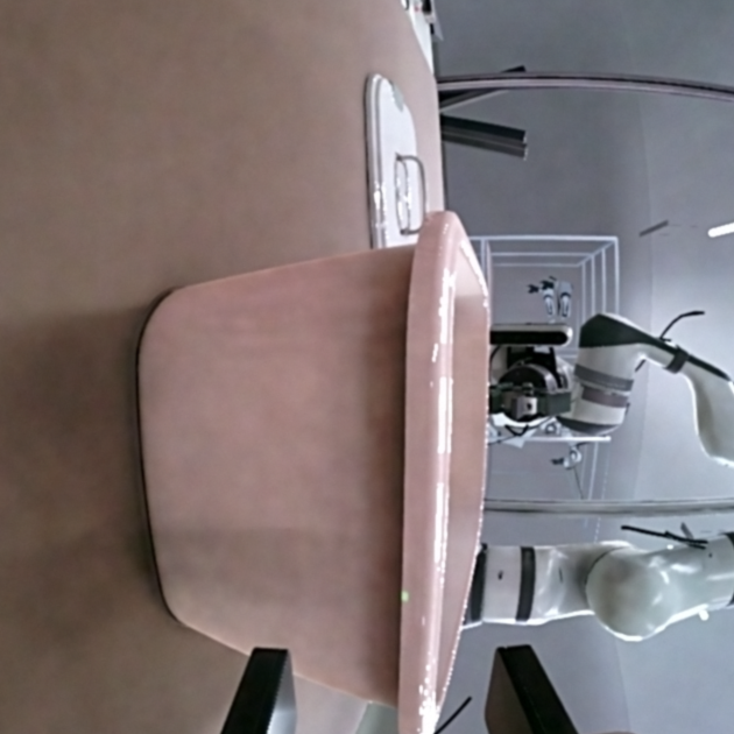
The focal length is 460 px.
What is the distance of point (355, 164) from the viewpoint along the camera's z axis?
48.1 cm

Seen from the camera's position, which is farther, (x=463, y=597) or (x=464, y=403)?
(x=464, y=403)

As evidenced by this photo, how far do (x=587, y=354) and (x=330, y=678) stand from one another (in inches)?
23.37

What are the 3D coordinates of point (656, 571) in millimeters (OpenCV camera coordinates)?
(334, 239, 425)

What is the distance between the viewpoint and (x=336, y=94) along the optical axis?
1.360 ft

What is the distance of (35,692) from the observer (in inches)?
4.64

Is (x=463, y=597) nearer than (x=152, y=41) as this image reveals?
No

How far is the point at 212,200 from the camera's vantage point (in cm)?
24.4

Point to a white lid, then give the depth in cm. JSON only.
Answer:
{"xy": [395, 225], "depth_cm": 58.7}

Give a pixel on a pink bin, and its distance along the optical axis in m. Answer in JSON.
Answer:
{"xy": [330, 540], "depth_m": 0.155}

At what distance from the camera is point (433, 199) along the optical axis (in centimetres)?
100.7

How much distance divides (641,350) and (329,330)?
0.60 meters

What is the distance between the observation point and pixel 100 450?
6.81 inches

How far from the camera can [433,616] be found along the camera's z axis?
0.13m

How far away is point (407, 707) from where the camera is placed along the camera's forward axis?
0.432ft

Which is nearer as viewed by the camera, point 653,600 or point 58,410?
point 58,410

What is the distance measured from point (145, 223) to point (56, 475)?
0.12m

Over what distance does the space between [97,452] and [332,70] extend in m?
0.42

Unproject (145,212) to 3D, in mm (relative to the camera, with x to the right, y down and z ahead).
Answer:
(-105, -73, 193)
